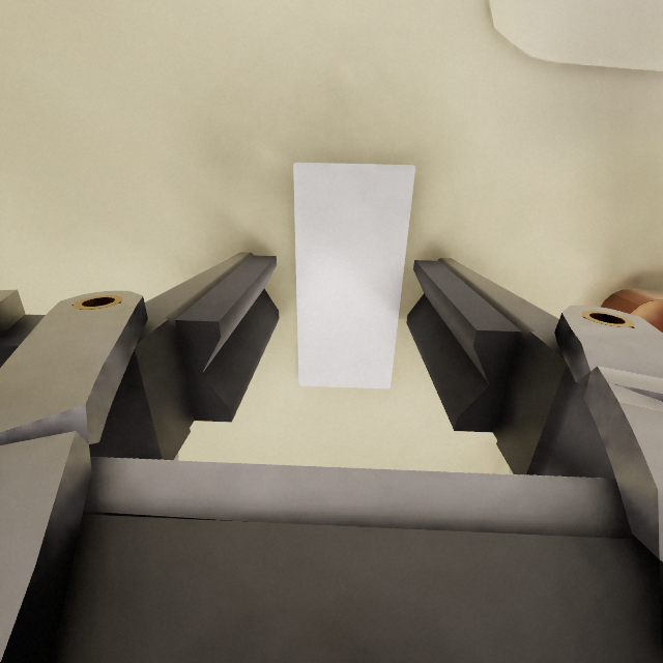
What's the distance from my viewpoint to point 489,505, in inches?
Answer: 1.0 inches
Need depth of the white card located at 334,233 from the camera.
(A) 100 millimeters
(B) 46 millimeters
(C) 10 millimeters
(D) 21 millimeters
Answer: (A)
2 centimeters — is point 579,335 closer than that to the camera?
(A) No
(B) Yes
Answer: (A)
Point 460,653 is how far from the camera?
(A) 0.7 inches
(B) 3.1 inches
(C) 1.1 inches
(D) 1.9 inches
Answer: (A)
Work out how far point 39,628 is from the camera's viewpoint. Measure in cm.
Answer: 1.5 centimeters
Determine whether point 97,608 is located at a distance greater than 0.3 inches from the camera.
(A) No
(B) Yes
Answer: (B)
